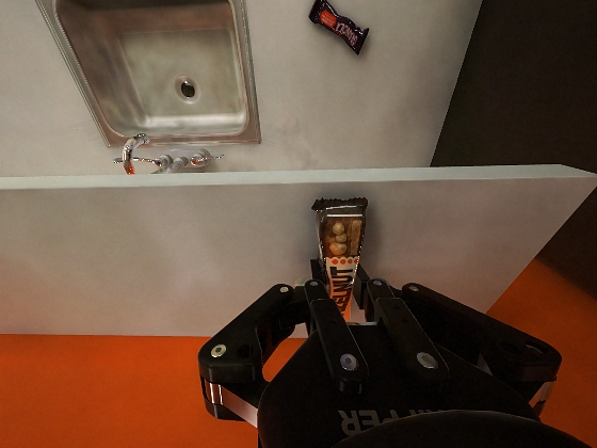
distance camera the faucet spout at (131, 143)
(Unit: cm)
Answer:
40.0 centimetres or so.
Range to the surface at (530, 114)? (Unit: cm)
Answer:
The camera is 35.9 centimetres from the surface at (530, 114).
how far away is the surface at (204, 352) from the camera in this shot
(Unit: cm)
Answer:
About 7.6 centimetres.
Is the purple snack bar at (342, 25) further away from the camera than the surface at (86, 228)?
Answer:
yes
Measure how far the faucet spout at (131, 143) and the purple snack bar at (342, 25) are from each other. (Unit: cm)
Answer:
Just about 52.0 centimetres.
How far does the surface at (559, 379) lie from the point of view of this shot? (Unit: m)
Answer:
It's roughly 0.211 metres from the lens.
